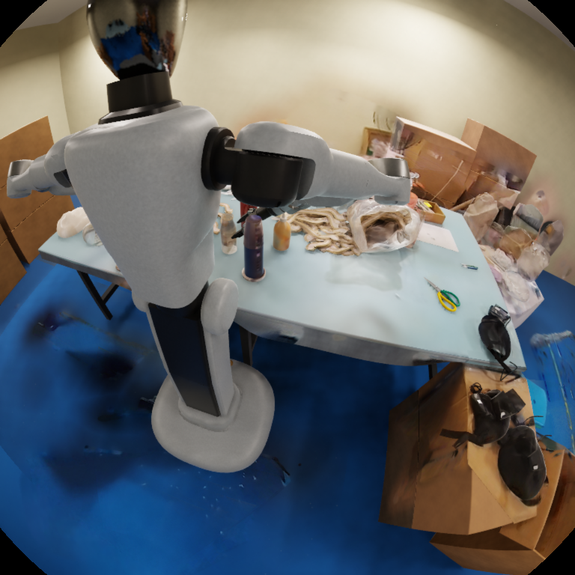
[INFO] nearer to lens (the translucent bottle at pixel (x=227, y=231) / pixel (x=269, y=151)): pixel (x=269, y=151)
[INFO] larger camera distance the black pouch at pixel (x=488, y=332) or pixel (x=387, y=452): pixel (x=387, y=452)
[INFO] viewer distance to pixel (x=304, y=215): 1.188 meters
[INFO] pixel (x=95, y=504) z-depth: 0.737 meters
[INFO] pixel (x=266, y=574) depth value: 0.661 meters
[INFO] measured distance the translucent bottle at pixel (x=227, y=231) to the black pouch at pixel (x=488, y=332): 1.126 meters
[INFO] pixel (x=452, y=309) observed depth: 0.890 meters
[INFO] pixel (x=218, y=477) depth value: 1.009 meters
